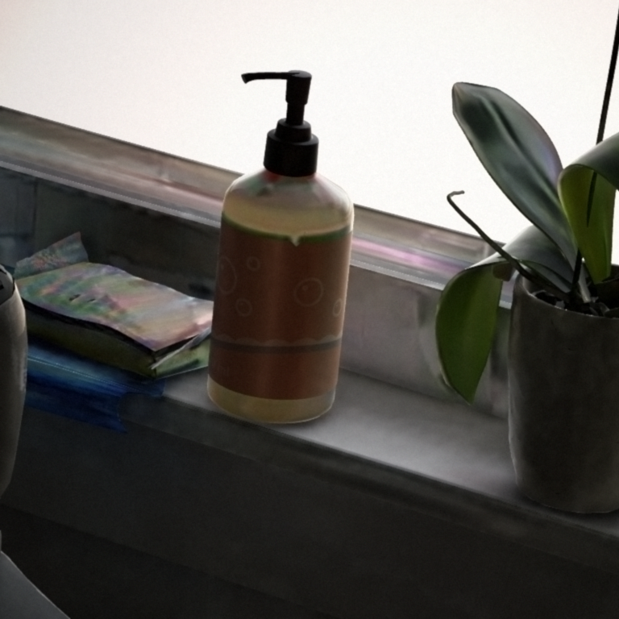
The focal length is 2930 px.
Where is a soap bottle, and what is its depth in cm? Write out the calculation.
Location: (297, 314)
Edge pixels: (269, 423), (291, 177)
Size in the image = √((291 − 269)² + (423 − 177)²) = 247 px
Actual size ≈ 12.8 cm
Depth = focal length × actual size / size in the image = 2930 × 12.8 / 247 = 151.8 cm
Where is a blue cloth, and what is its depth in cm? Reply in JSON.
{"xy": [60, 369], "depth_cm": 153.4}
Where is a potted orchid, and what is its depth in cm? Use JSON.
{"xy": [589, 438], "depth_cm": 141.4}
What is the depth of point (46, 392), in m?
1.528
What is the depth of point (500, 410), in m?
1.548
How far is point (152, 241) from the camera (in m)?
1.631
